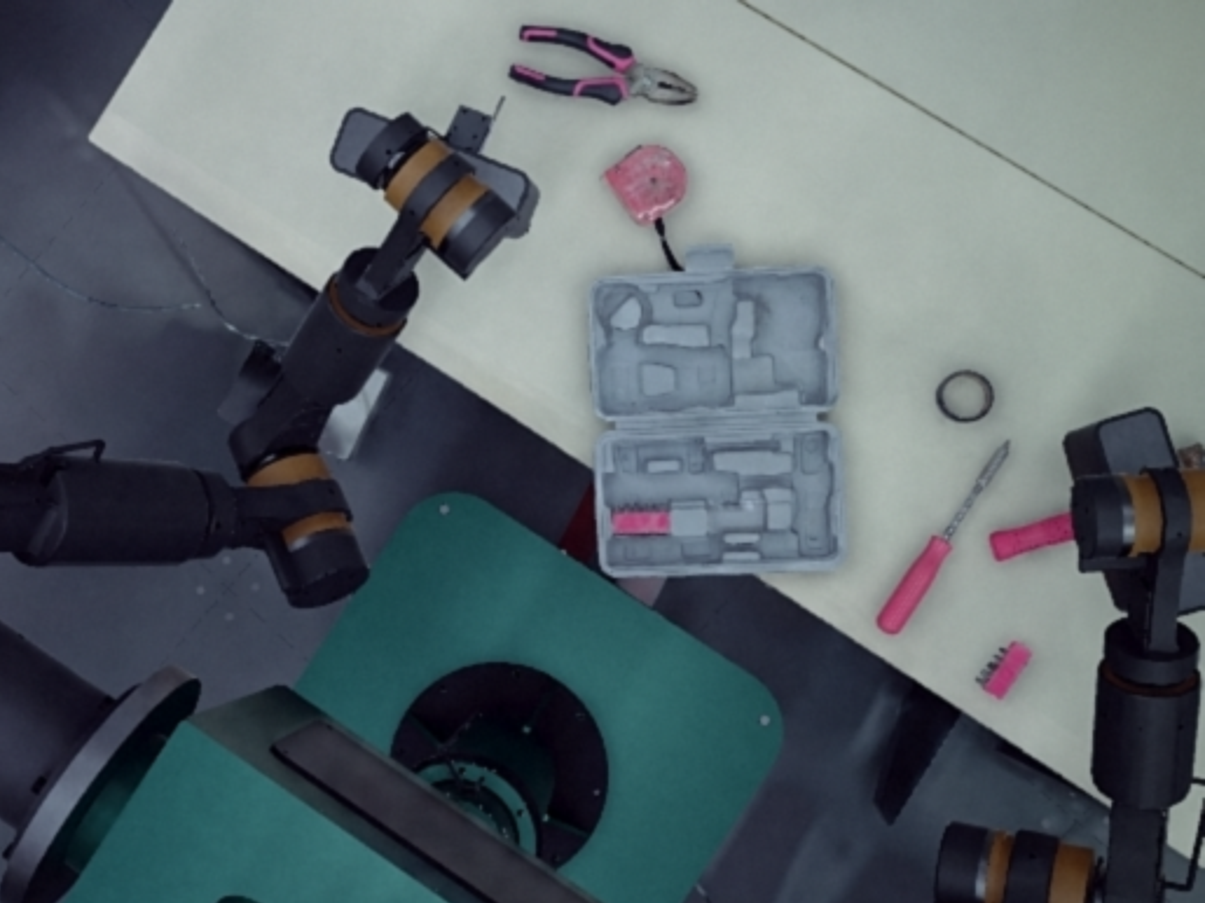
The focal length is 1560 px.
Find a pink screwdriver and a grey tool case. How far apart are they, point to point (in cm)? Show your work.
Pink screwdriver: pixel (887, 623), depth ≈ 123.1 cm
Grey tool case: pixel (747, 494), depth ≈ 126.0 cm
Gap in the image plane ≈ 14.6 cm
Depth gap = 126.0 - 123.1 = 2.9 cm
Straight-line distance = √(gap in the image plane² + depth gap²) = √(14.6² + 2.9²) = 14.9 cm
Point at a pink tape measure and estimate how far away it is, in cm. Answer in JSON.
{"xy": [653, 190], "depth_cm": 127.8}
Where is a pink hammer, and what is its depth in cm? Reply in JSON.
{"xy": [1021, 534], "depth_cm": 123.4}
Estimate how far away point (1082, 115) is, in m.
1.264
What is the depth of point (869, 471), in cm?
126.5
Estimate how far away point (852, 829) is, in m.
1.969
